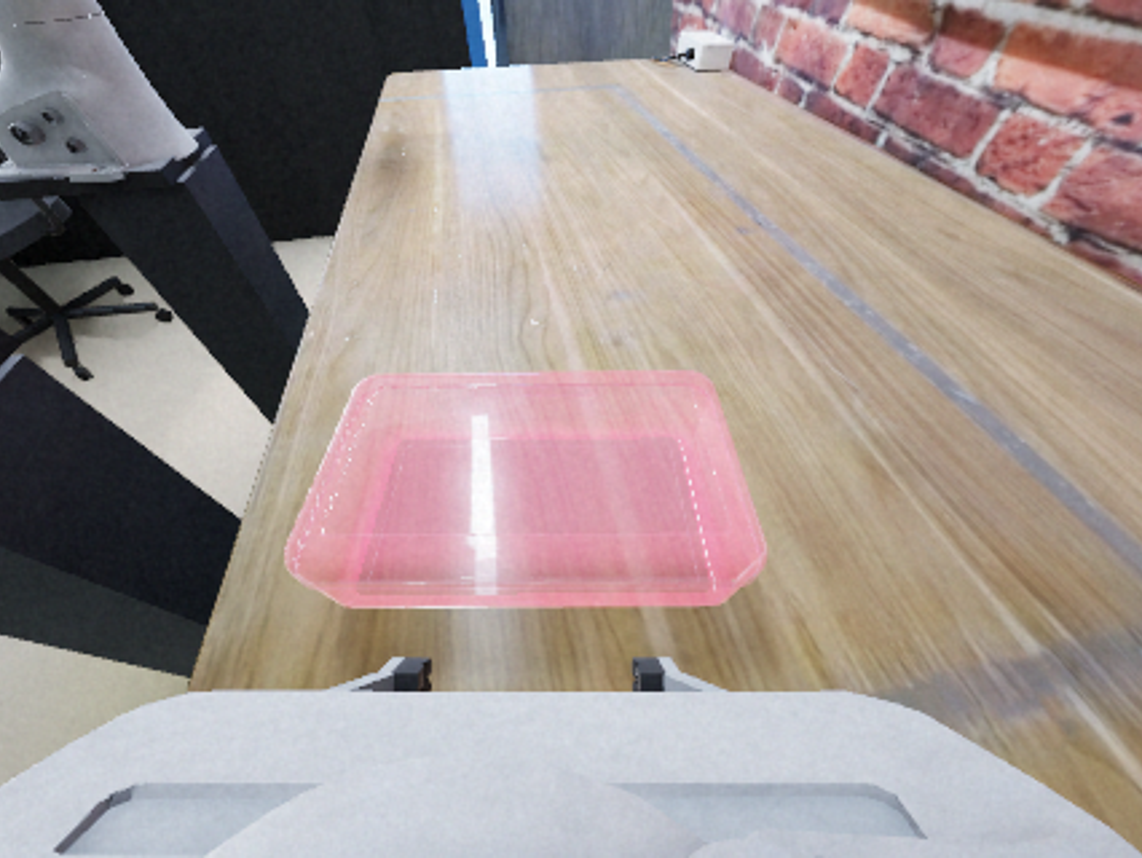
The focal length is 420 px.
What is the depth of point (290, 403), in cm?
30.2
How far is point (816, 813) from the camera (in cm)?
7.5
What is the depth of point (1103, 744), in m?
0.174
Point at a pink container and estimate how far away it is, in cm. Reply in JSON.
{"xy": [475, 516], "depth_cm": 17.9}
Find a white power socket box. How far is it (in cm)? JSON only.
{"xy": [690, 44], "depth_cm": 90.6}
